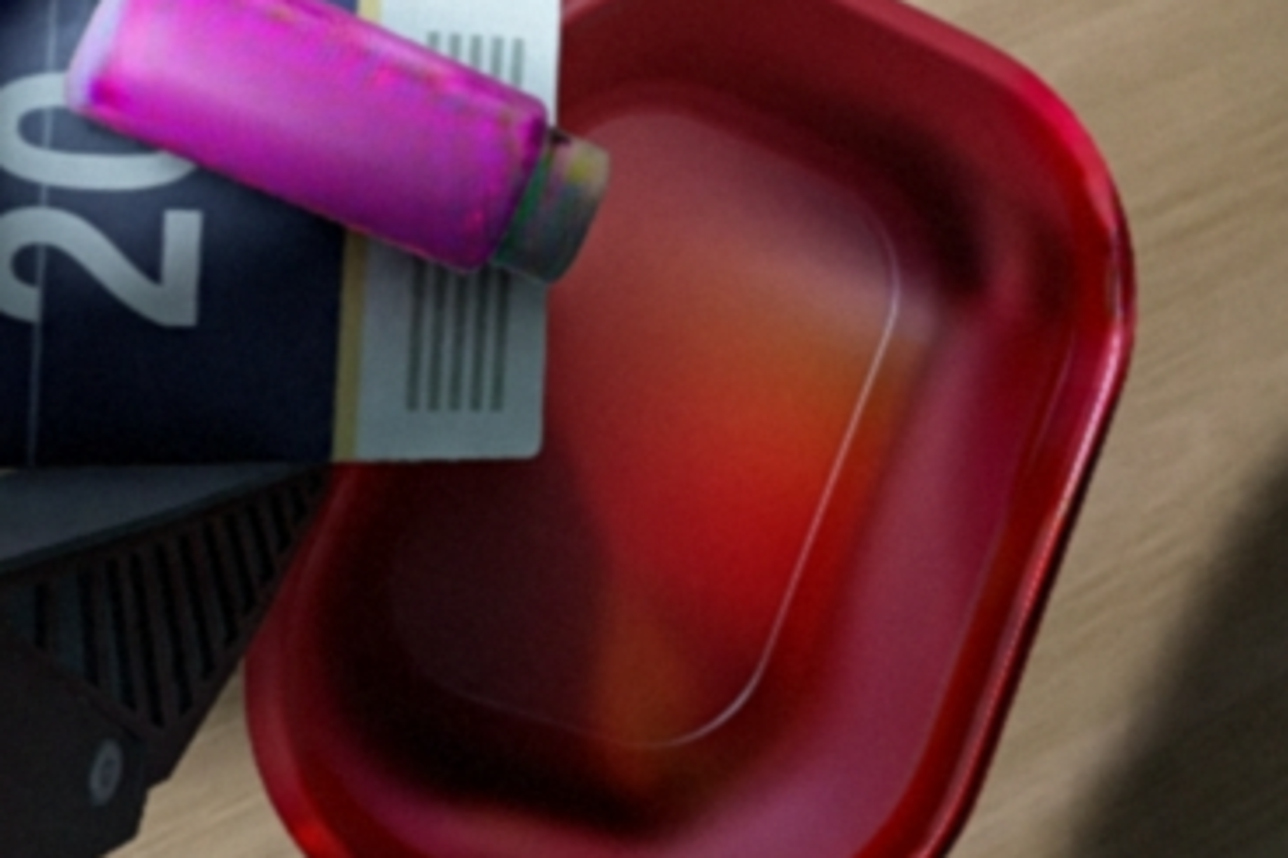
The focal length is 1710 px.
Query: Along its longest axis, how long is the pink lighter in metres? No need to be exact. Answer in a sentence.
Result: I'd say 0.06 m.
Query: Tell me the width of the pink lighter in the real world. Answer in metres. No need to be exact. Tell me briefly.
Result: Somewhere near 0.02 m.
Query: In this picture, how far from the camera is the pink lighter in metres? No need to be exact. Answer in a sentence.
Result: It's roughly 0.18 m from the lens.
